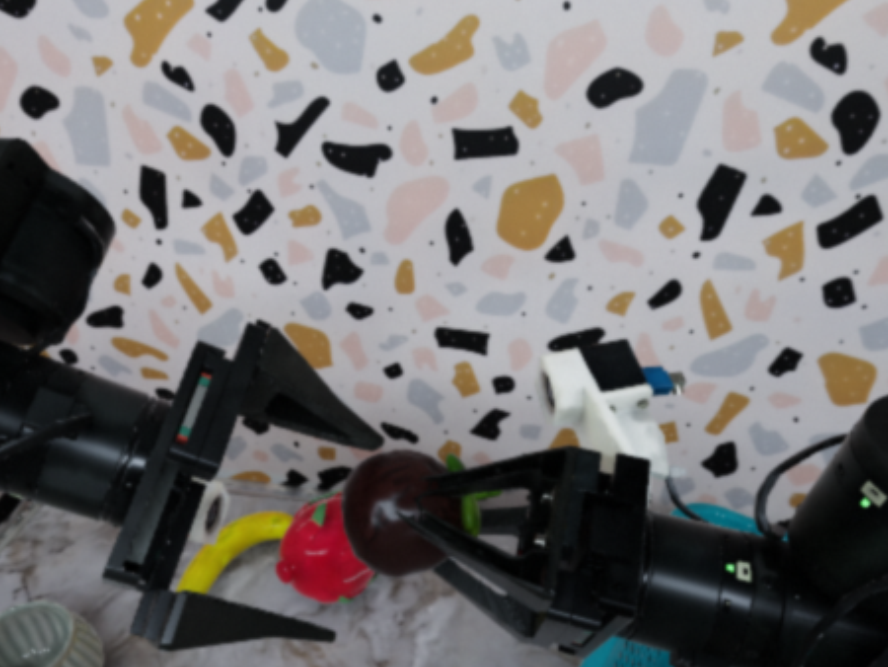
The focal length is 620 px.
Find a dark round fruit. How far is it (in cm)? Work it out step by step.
Location: (371, 494)
Opposite edges: (386, 576), (409, 450)
Span in the image = sqrt((409 - 386)^2 + (576 - 450)^2) = 128 px
Actual span: about 5.8 cm
Depth = focal length * actual span / span in the image = 620 * 5.8 / 128 = 28.1 cm
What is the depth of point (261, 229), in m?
0.600
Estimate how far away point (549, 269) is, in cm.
56.6
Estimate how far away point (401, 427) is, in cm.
69.5
